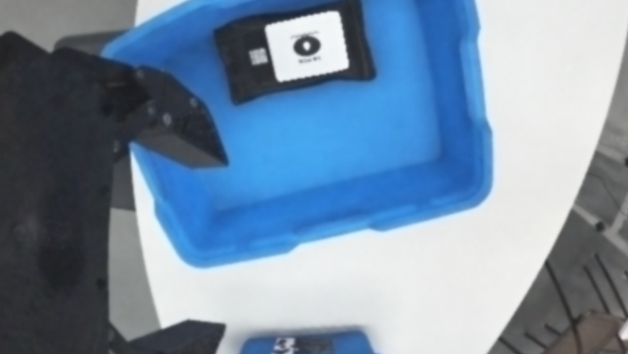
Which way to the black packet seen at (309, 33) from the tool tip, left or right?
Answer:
right
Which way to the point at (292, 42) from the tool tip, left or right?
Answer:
right
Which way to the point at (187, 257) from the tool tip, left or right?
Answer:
left
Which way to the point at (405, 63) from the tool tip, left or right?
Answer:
right
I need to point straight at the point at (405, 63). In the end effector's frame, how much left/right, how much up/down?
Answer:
13.1 centimeters to the right, then 17.9 centimeters up
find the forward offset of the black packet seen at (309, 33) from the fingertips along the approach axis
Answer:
4.3 centimeters
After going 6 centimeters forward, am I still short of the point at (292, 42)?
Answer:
no
